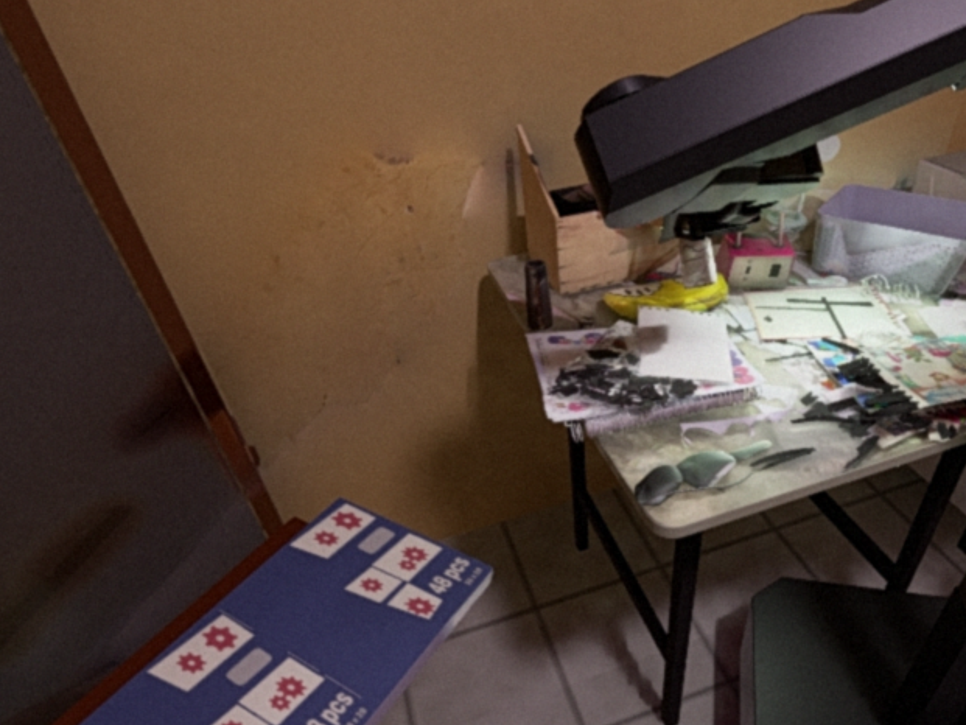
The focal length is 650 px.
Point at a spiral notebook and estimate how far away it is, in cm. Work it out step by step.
Location: (702, 403)
Opposite edges: (586, 428), (754, 393)
Span in pixels = sqrt((754 - 586)^2 + (428 - 393)^2) = 172 px
True span: about 24.0 cm
Distance = focal length * true span / span in pixels = 650 * 24.0 / 172 = 90.7 cm
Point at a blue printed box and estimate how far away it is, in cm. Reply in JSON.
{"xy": [339, 623], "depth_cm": 79.5}
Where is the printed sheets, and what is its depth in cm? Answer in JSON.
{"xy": [565, 350], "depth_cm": 100.5}
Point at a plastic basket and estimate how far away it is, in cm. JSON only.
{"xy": [937, 251], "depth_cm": 106.7}
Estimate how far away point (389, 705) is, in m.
0.726
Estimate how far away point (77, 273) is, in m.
1.116
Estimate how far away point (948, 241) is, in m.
1.049
